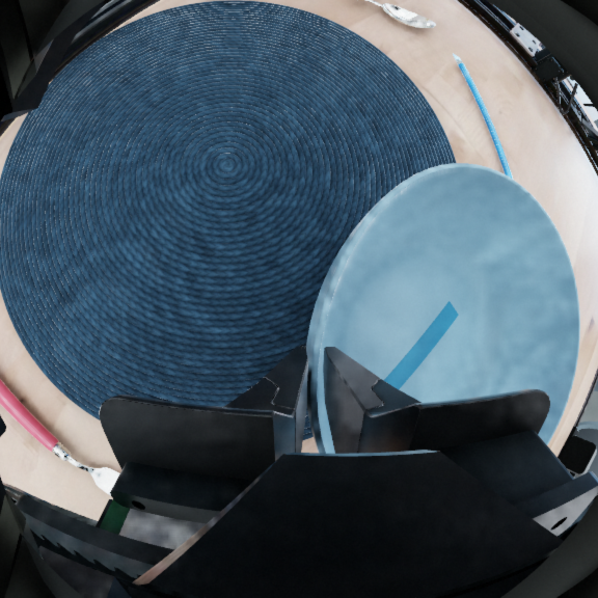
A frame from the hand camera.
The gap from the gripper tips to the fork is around 21.9 centimeters.
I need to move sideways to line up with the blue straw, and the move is 19.6 centimeters right.
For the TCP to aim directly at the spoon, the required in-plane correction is 12.0 centimeters right and 28.8 centimeters up.
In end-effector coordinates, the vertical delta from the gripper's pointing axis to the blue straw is 12.7 centimeters up.
